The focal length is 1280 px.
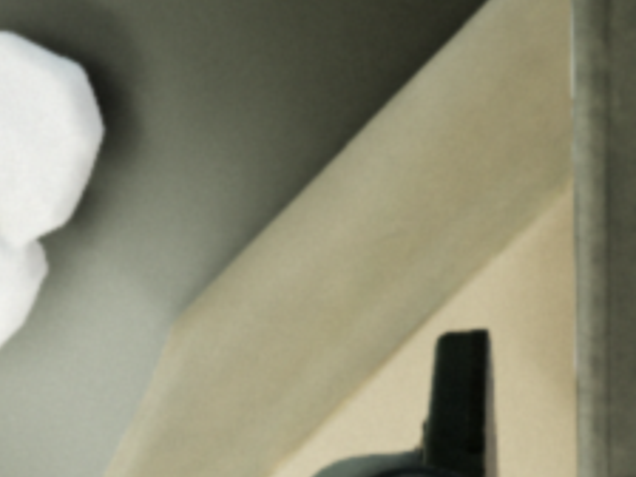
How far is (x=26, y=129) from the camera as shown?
51.4cm

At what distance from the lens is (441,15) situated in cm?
50.9

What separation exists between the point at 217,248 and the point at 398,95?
0.362 ft

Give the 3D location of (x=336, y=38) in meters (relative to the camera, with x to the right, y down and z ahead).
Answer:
(0.008, -0.081, 0.520)

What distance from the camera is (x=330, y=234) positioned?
429mm

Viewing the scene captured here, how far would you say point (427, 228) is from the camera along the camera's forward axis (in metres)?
0.33

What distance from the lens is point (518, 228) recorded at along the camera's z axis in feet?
0.85

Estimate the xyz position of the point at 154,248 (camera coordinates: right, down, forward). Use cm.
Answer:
(-6.9, 0.4, 57.2)

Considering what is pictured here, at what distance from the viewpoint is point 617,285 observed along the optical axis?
0.751ft

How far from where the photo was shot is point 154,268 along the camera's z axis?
1.890 feet

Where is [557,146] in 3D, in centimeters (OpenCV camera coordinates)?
(5.4, -2.1, 28.4)

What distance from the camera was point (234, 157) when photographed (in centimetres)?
54.9

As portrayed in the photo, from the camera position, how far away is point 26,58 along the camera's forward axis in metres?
0.51
